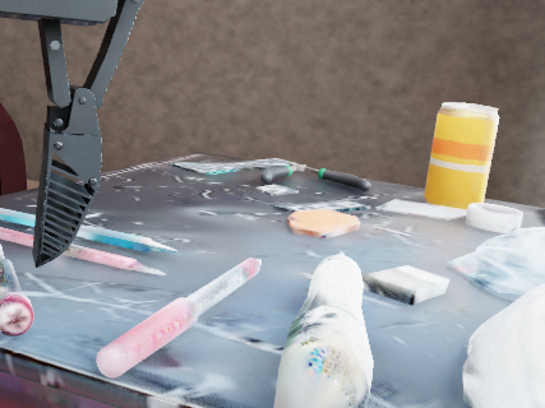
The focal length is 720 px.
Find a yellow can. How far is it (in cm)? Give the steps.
Position in the image: (453, 131)
Edge pixels: (431, 150), (491, 160)
Apparent size = √((491 − 431)² + (160 − 150)²) = 61 px
Actual size ≈ 5.3 cm
Distance from the camera = focal length × actual size ÷ apparent size = 720 × 5.3 ÷ 61 = 62.6 cm
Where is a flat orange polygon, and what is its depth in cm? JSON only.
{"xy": [298, 221], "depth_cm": 53.2}
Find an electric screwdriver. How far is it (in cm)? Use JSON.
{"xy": [335, 360], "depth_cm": 22.7}
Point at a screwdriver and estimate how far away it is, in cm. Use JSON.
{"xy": [19, 310], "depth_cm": 28.9}
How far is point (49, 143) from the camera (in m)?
0.308
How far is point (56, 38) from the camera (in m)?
0.299
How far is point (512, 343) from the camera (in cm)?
25.8
